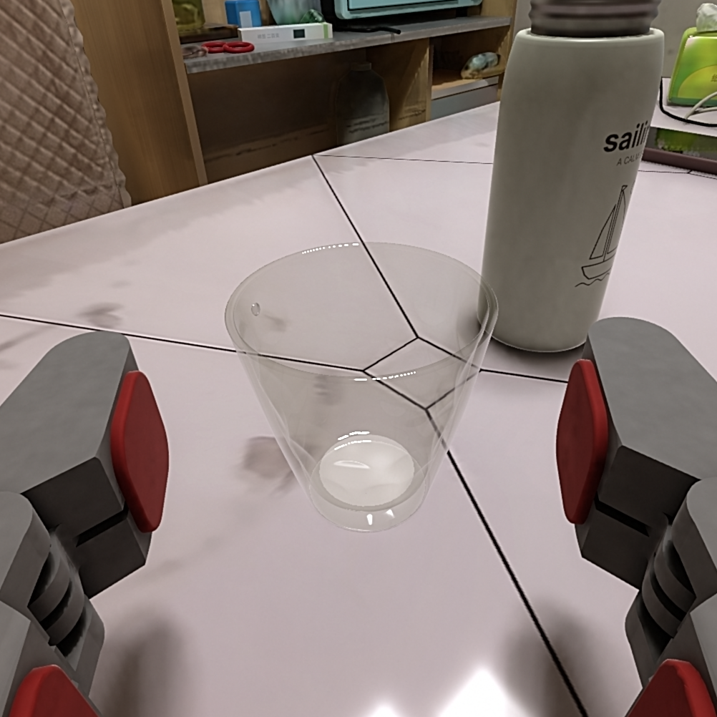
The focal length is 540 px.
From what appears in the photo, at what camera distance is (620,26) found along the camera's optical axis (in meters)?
0.207

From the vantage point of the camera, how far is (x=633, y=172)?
24.0 centimetres

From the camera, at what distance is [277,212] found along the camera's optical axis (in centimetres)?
46.8

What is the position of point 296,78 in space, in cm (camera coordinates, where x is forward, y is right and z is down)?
(120.6, -13.8, -62.4)

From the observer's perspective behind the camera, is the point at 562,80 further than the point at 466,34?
No

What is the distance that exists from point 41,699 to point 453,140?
25.76 inches

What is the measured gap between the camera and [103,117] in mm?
1033

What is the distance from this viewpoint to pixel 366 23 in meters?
1.255

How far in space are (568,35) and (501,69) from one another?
4.173 ft

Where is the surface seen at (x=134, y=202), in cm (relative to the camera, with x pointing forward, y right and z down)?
(125.0, -51.8, -36.1)

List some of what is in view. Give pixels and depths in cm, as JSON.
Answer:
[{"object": "tissue", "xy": [705, 20], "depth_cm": 69.4}, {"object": "clear cup", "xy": [359, 413], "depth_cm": 14.6}, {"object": "insulated bottle", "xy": [563, 138], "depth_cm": 22.5}]

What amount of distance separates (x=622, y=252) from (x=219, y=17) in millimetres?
1206

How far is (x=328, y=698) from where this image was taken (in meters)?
0.158

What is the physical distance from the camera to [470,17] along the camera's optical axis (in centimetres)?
129.7

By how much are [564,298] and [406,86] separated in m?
1.152

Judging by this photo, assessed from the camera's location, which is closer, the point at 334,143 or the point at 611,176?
the point at 611,176

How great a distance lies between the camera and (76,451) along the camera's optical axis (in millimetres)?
99

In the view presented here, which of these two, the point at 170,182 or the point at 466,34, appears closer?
the point at 170,182
